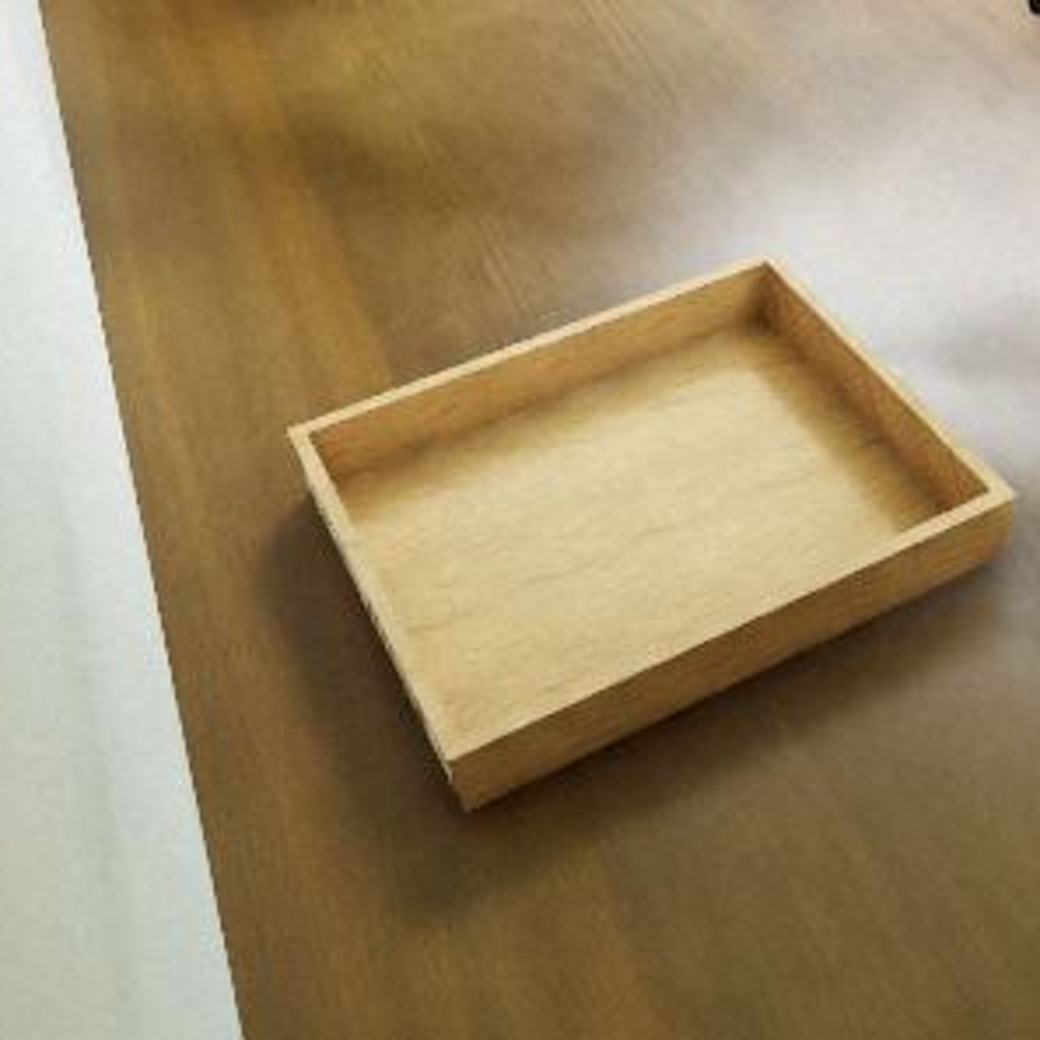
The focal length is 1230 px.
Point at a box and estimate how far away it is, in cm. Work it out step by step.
Pixel: (551, 621)
Edge pixels: (374, 622), (899, 369)
Apparent size = sqrt((899 - 374)^2 + (622 - 369)^2) = 583 px
Physical size: about 28.8 cm
Depth = focal length * physical size / apparent size = 1230 * 28.8 / 583 = 60.8 cm
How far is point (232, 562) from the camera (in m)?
0.62
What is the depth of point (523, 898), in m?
0.50
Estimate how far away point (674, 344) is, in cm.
69.7
